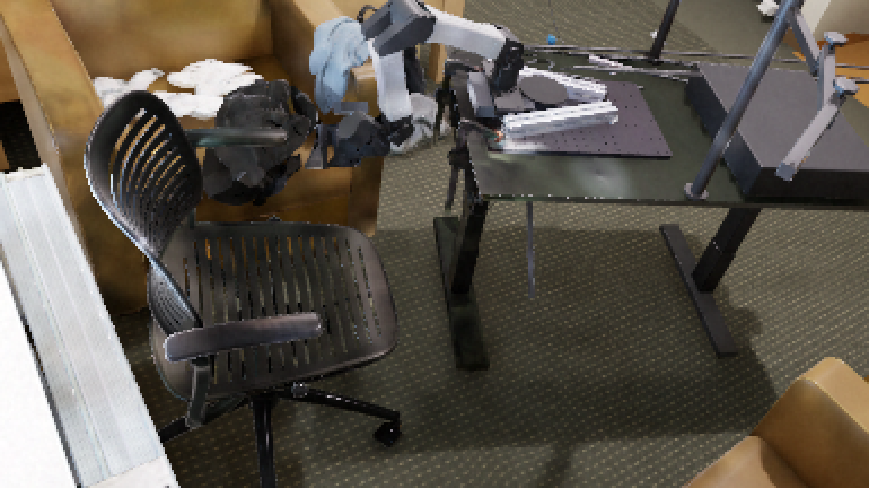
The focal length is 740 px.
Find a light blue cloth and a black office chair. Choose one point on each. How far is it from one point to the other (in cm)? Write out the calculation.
Light blue cloth: at (328, 57), depth ≈ 187.0 cm
Black office chair: at (276, 321), depth ≈ 125.6 cm
Offset across the image ≈ 61.6 cm
Depth offset = 187.0 - 125.6 = 61.4 cm
Straight-line distance = sqrt(offset across the image^2 + depth offset^2) = sqrt(61.6^2 + 61.4^2) = 87.0 cm
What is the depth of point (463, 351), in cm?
207.4
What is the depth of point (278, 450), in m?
1.850
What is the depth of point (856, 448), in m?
1.458
